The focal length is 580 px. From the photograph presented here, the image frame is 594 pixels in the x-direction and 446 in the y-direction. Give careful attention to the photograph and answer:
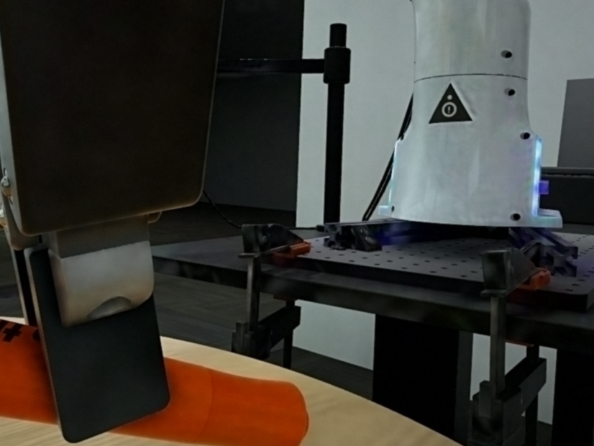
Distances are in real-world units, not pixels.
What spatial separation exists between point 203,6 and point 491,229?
28.29 inches

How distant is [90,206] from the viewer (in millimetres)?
81

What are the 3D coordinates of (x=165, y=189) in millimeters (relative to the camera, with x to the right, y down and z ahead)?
(-20, -5, 86)

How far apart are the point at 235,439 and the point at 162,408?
25mm

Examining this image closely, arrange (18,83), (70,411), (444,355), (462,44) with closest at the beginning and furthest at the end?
(18,83), (70,411), (444,355), (462,44)

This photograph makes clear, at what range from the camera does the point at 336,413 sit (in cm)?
34.7

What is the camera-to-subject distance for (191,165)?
0.281 feet

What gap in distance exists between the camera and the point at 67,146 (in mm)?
73

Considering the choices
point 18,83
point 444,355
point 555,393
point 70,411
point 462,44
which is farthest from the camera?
point 555,393

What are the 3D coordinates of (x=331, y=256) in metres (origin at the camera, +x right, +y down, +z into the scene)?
(0.032, 0.032, 0.550)

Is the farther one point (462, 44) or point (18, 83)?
point (462, 44)

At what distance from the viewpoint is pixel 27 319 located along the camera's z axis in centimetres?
12.1

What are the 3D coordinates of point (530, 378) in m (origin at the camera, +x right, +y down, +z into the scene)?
(0.165, 0.110, 0.421)

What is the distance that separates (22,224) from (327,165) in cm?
80.2

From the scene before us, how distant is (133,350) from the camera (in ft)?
0.371

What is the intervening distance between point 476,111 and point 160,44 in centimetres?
51.5

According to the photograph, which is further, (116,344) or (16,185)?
(116,344)

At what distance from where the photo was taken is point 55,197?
7.7 cm

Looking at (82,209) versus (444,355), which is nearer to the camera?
(82,209)

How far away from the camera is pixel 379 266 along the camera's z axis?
1.649 feet

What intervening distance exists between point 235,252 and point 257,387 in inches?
19.61

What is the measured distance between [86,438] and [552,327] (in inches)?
13.34

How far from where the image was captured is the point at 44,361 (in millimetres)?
110
